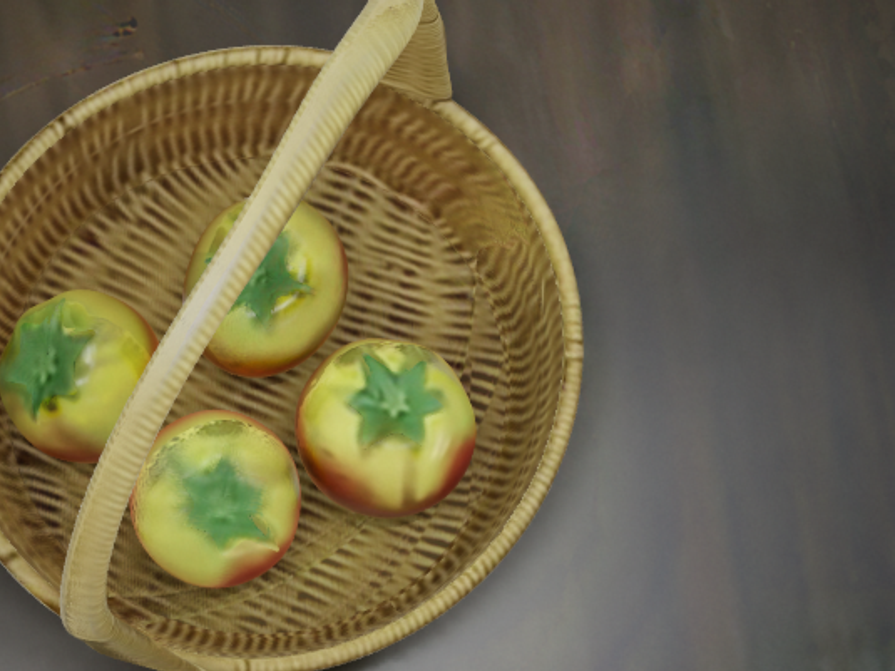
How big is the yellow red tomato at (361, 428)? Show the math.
True size ≈ 7.3 cm
Edges: (294, 428), (476, 428)
Size in the image = 476 − 294 = 182 px
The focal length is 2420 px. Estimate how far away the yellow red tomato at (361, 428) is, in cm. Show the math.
Depth = focal length × true size ÷ size in the image = 2420 × 7.3 ÷ 182 = 97.1 cm
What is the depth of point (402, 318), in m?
1.015
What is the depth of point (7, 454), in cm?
100.1
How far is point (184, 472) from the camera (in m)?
0.941
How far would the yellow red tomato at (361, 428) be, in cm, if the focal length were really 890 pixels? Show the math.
Depth = focal length × true size ÷ size in the image = 890 × 7.3 ÷ 182 = 35.7 cm
